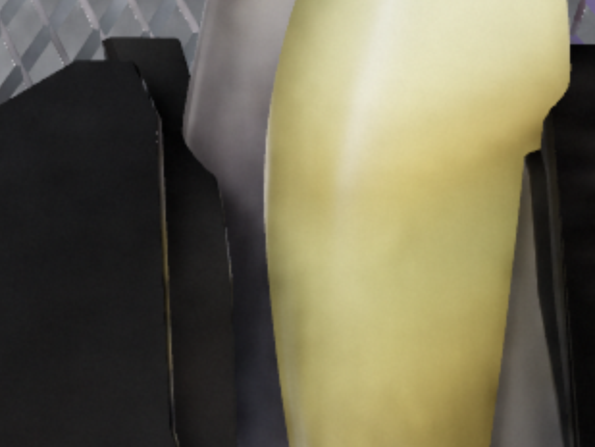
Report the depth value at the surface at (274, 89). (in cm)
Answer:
around 10.9cm
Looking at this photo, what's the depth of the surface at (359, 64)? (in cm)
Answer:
around 10.6cm
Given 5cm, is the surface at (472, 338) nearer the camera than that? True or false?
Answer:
false
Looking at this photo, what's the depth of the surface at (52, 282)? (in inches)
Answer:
around 4.1in
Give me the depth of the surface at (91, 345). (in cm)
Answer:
around 10.1cm
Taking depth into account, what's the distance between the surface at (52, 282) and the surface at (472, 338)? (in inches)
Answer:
around 1.0in
